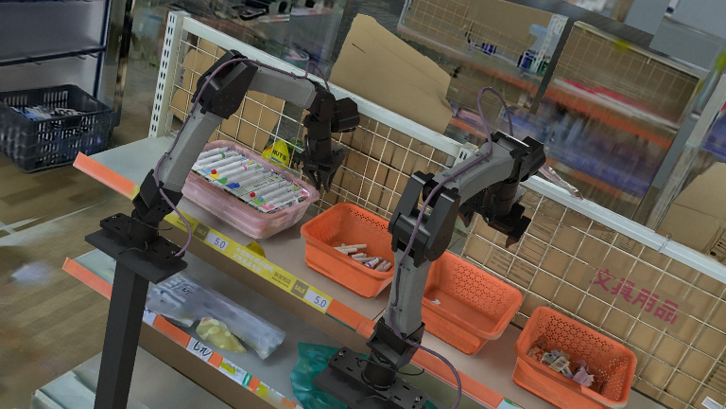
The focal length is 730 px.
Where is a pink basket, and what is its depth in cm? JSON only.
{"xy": [198, 192], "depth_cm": 184.9}
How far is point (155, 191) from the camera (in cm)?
154.7
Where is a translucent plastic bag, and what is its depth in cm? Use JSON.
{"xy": [181, 309], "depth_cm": 194.6}
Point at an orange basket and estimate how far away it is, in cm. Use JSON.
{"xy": [597, 351], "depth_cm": 170.4}
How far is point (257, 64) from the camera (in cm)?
154.7
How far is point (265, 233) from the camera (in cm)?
180.6
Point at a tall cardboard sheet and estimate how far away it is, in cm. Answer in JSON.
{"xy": [381, 62], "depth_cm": 180.2}
